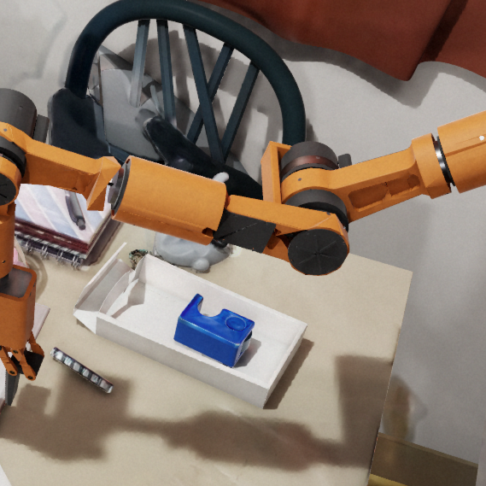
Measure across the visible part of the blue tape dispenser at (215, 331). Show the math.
Real size ≈ 8.2 cm
Opposite edges: (180, 313), (242, 345)
Apparent size = √((242 - 180)² + (345 - 313)²) = 70 px
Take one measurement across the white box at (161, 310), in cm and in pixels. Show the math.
Real size ≈ 26.2 cm
Opposite edges: (91, 279), (286, 367)
Apparent size = √((286 - 91)² + (367 - 279)²) = 214 px
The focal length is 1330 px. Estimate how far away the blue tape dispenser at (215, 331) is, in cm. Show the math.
Distance = focal length · real size / apparent size = 1330 · 8.2 / 70 = 155.8 cm
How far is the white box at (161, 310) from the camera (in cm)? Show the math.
Distance = focal length · real size / apparent size = 1330 · 26.2 / 214 = 162.8 cm
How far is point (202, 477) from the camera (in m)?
1.419
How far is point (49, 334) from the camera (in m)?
1.542
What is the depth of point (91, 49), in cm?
200.0
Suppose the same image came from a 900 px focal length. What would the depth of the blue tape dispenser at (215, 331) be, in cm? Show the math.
Distance = focal length · real size / apparent size = 900 · 8.2 / 70 = 105.4 cm
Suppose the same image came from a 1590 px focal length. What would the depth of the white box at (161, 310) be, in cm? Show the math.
Distance = focal length · real size / apparent size = 1590 · 26.2 / 214 = 194.7 cm
